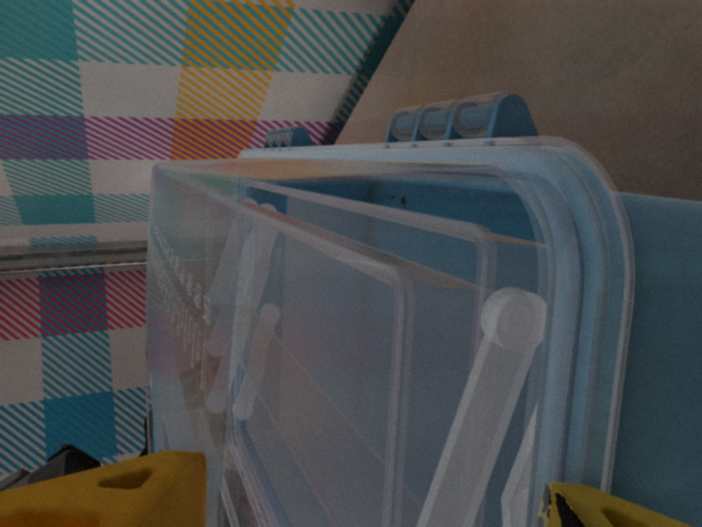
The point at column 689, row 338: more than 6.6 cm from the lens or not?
Yes
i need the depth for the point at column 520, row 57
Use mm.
It's 388 mm away.
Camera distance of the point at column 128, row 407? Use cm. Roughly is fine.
90 cm, roughly.
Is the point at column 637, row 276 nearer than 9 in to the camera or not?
Yes
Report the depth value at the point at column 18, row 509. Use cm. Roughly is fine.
About 7 cm from the camera.
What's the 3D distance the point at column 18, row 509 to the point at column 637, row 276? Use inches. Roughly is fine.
Around 3 in.
